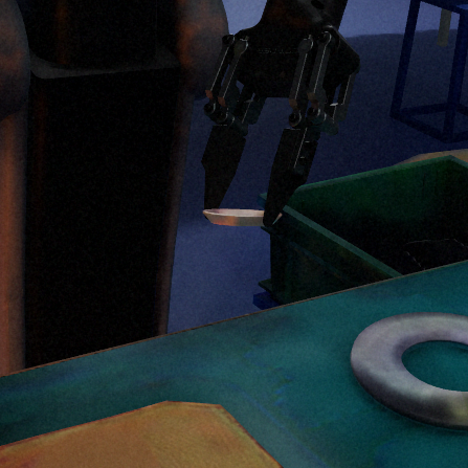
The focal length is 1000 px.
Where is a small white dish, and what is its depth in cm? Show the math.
Position in the image: (243, 219)
Edges: (206, 217), (262, 217)
Size in the image = 262 − 206 = 56 px
True size ≈ 3.5 cm
Distance from the camera = focal length × true size / size in the image = 1000 × 3.5 / 56 = 62.5 cm
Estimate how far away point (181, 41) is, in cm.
102.8
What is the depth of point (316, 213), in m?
1.618
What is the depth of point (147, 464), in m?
0.542
